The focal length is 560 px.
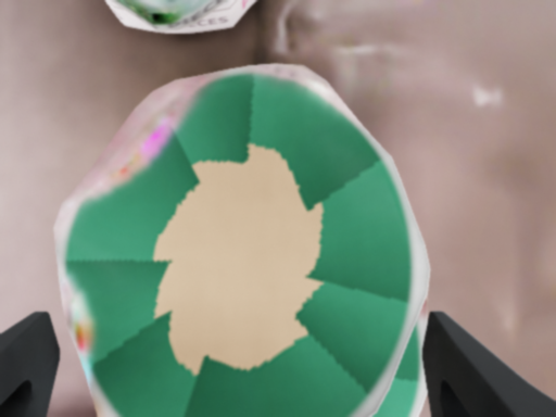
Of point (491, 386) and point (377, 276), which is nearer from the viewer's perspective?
point (491, 386)

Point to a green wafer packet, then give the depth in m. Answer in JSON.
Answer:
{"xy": [312, 264], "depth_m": 0.126}

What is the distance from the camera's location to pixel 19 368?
11.0 centimetres

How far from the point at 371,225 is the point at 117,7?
0.517 feet

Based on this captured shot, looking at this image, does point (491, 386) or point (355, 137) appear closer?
point (491, 386)

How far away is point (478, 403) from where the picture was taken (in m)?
0.10

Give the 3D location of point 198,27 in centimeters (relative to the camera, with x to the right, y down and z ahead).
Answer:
(-3.4, -7.7, 24.1)

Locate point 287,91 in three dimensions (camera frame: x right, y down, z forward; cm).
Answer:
(0.2, -2.7, 13.1)

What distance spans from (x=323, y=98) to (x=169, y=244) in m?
0.05

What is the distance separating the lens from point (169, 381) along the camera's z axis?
12.2 centimetres

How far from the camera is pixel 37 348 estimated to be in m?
0.12

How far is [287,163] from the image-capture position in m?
0.13

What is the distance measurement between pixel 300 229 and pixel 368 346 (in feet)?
0.10

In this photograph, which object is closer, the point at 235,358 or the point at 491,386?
the point at 491,386

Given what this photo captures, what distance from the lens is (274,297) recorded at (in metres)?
0.12

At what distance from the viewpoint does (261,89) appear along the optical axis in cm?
13.0

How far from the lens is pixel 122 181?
0.421ft

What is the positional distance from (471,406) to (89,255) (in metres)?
0.09
